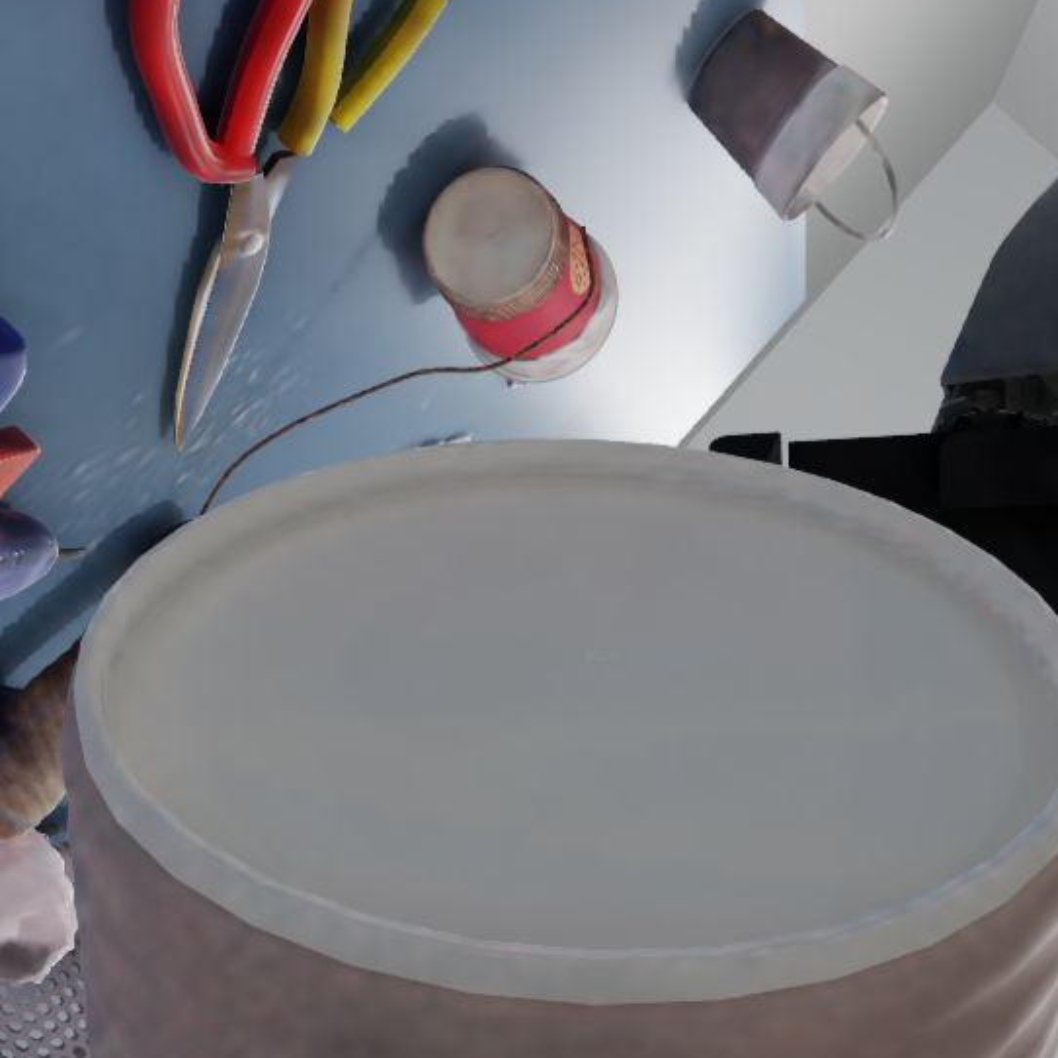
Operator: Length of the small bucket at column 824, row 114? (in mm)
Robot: 118mm.
